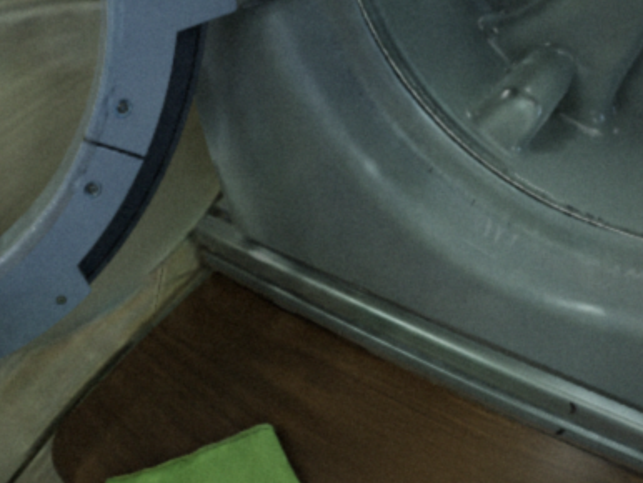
Prompt: depth of the spot at pixel (107, 205)
Report lengths in mm.
Response: 159

Prompt: Does the spot at pixel (343, 473) appear deeper in the image than the spot at pixel (630, 197)? Return a boolean.
Response: true

Prompt: How far does the camera sit from the spot at pixel (580, 250) (mm)?
Response: 159

Prompt: How far off is the spot at pixel (562, 102) from whoever took this picture (mm)?
Response: 196

Prompt: Quick check: how far is the spot at pixel (107, 205) from the spot at pixel (630, 197) (mm)?
Response: 213

Prompt: Less than 63mm from the camera: is that where the spot at pixel (2, 260) is? Return a boolean.
Response: false

